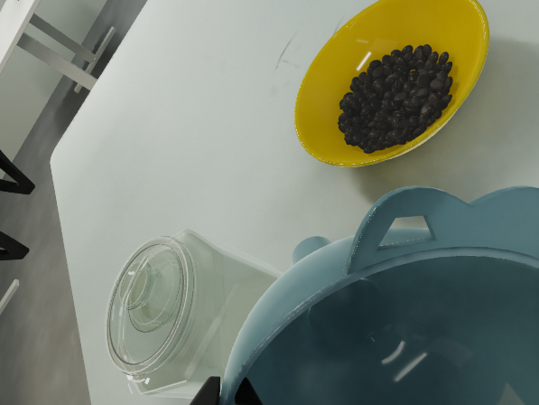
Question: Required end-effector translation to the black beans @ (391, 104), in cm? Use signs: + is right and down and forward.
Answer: (+12.7, -6.7, +25.0)

